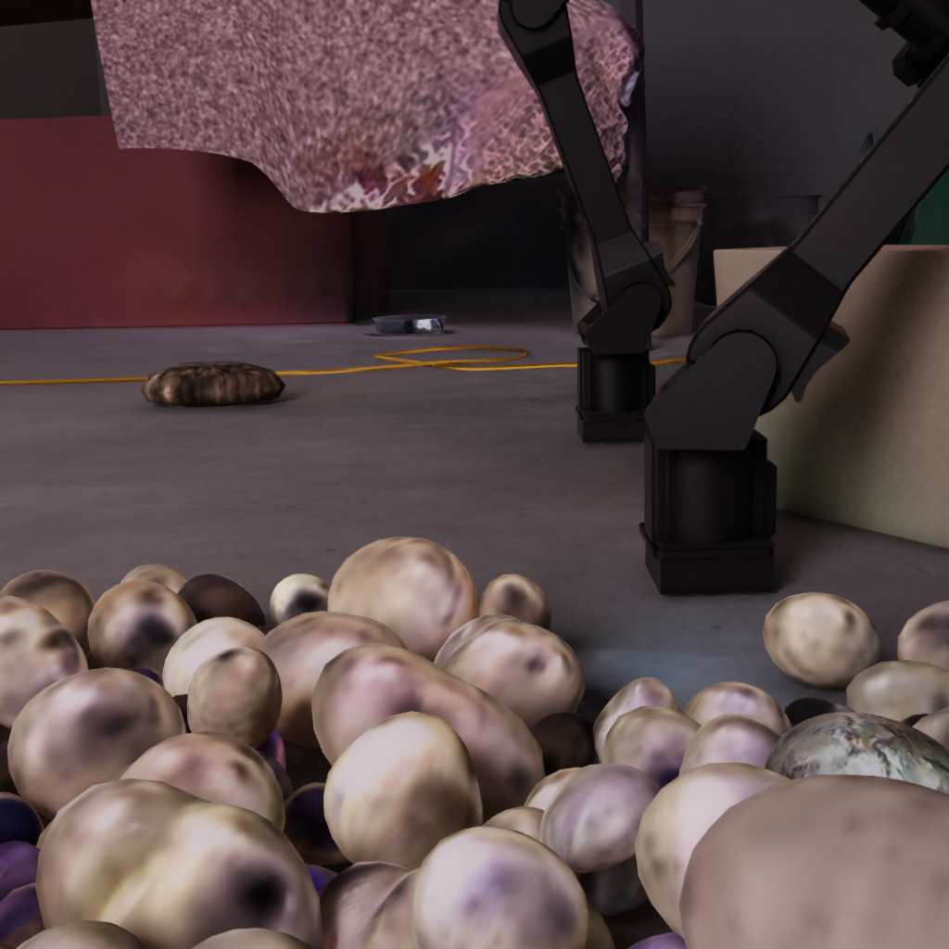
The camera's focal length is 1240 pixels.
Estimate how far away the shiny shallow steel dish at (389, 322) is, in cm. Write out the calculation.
Physical size ~ 12.5 cm
Edges: (375, 323), (443, 323)
Size in the image = 443 - 375 = 68 px
Distance from the camera = focal length * physical size / size in the image = 1240 * 12.5 / 68 = 227.9 cm
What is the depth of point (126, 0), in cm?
196.5
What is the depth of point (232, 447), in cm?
115.8
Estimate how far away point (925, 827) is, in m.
0.193
